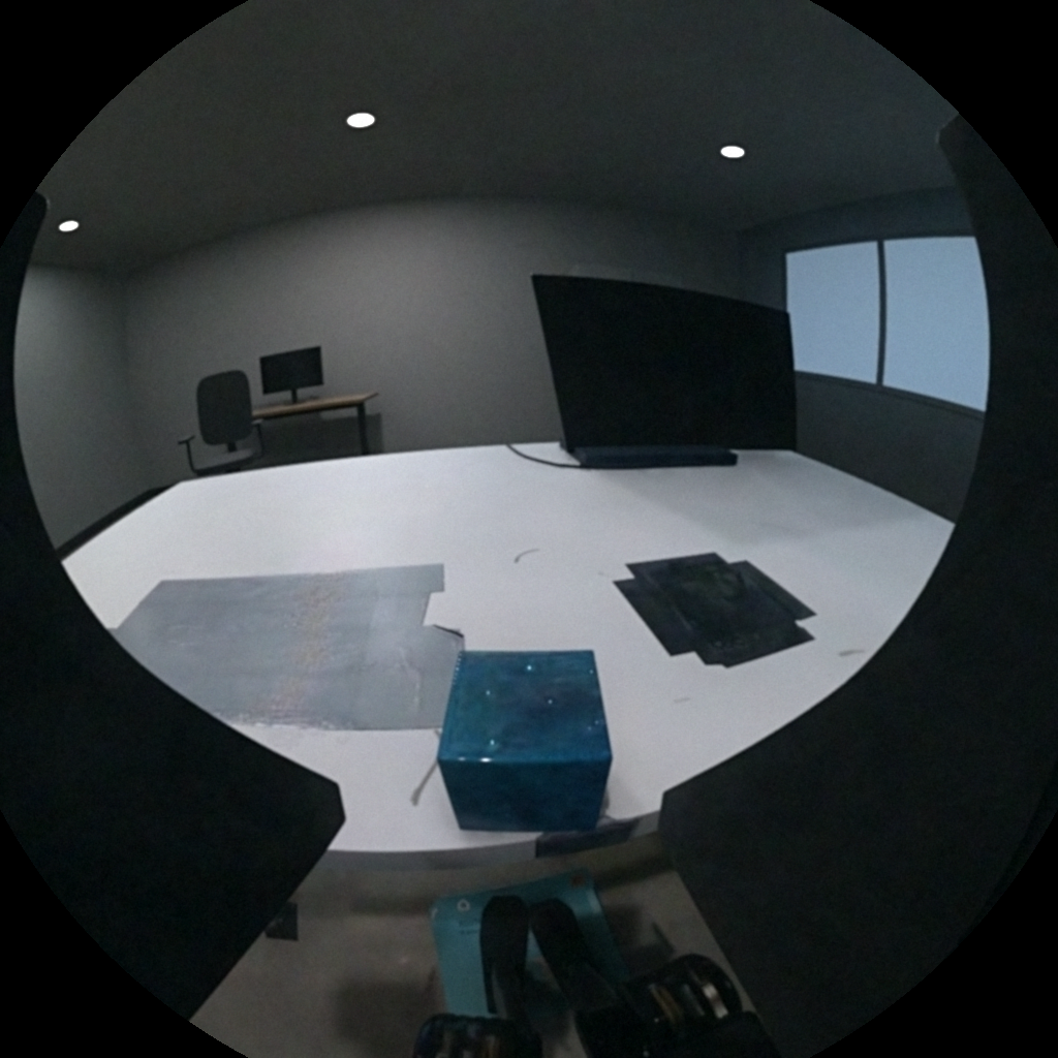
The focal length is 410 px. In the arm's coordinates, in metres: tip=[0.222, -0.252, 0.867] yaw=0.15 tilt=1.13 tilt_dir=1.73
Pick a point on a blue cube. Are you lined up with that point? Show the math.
Blue cube: pixel (492, 765)
Where the gripper would land if lowered vertically: (531, 988)
Offset right in the image: about -0.006 m
Offset up in the image: about 0.035 m
Image right, in the arm's axes = (cos(yaw), sin(yaw)) = (cos(0.15), sin(0.15)) = (0.989, 0.149)
Image up, in the arm's axes = (-sin(yaw), cos(yaw)) = (-0.149, 0.989)
Move = offset right * image right + offset up * image up = -0.006 * (0.989, 0.149) + 0.035 * (-0.149, 0.989) = (-0.011, 0.034) m
New position = tip + move = (0.222, -0.252) + (-0.011, 0.034) = (0.211, -0.218) m
Distance to move = sqrt((-0.011)^2 + 0.034^2) = 0.036 m
Lined up (within 0.02 m)? 0.036 >= 0.02, so no
